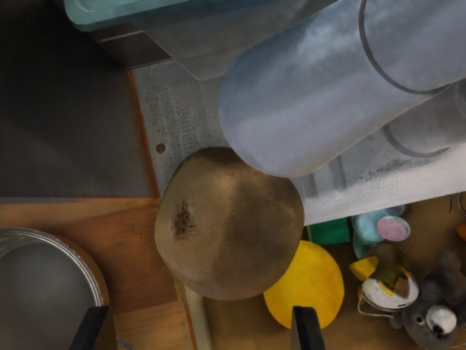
Could you work out the full three-part move from my fingertips to the spot at <86, 83> in inches? No need to be exact. Left: 2 inches / up: 3 inches / forward: 2 inches.
How far is the spot at <86, 159> from the end effector fingertips in inches? No need to be exact. Approximately 3 inches.
How far is the spot at <371, 293> in front of your fingers, counting only the gripper's forward direction in inches? No need to be exact. Approximately 5 inches.
